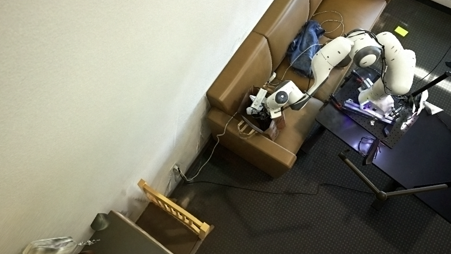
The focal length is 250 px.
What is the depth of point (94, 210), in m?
1.264
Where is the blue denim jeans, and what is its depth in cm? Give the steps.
Location: (306, 42)
Opposite edges: (295, 72), (314, 20)
Apparent size = sqrt((314 - 295)**2 + (72 - 20)**2) = 55 px
Real size ~ 44.1 cm
Distance from the camera = focal length * real size / apparent size = 250 * 44.1 / 55 = 200.5 cm
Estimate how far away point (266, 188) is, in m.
2.331
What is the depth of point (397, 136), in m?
1.618
